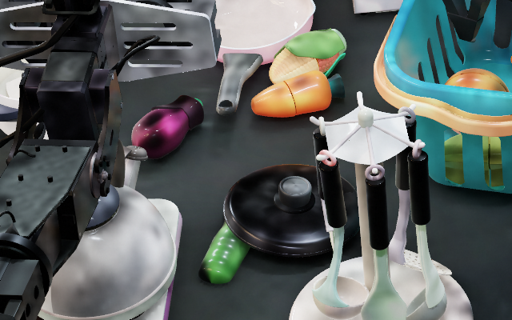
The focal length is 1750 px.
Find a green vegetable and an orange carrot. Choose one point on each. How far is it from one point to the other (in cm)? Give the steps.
Green vegetable: at (222, 258), depth ≈ 137.8 cm
Orange carrot: at (278, 97), depth ≈ 149.7 cm
Gap across the image ≈ 13.9 cm
Depth gap = 149.7 − 137.8 = 11.9 cm
Distance = √(gap across the image² + depth gap²) = √(13.9² + 11.9²) = 18.3 cm
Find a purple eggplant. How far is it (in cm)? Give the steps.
Pixel: (189, 114)
Opposite edges: (152, 108), (182, 139)
Size in pixels = √((182 − 152)² + (139 − 108)²) = 43 px
Physical size ≈ 3.8 cm
Distance = focal length × physical size ÷ size in pixels = 1750 × 3.8 ÷ 43 = 154.7 cm
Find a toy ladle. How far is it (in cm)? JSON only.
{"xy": [347, 294], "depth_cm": 129.4}
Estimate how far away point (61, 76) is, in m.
1.03
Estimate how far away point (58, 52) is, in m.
1.05
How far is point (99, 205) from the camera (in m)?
1.29
